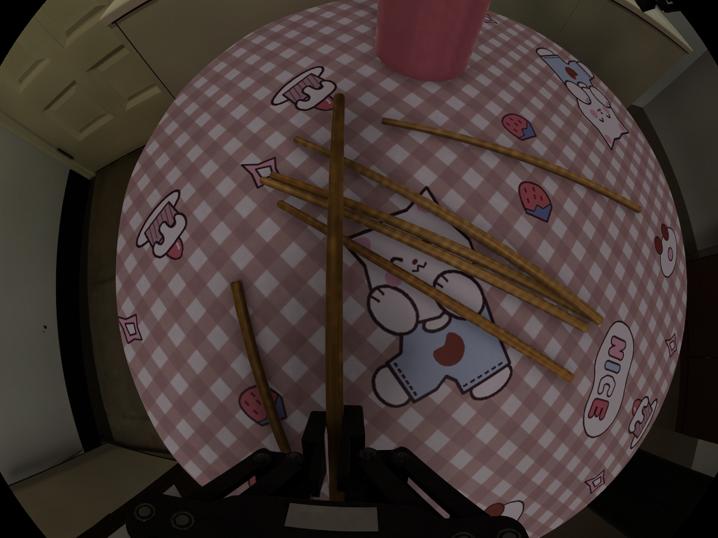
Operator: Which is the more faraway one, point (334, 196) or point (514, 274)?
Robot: point (514, 274)
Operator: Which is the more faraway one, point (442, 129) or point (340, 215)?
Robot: point (442, 129)
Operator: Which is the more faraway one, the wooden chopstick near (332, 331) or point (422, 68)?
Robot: point (422, 68)
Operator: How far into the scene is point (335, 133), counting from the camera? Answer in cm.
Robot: 10.7
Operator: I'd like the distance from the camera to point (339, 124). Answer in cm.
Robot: 10.8
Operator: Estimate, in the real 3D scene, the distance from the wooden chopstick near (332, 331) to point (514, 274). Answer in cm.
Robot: 12.9
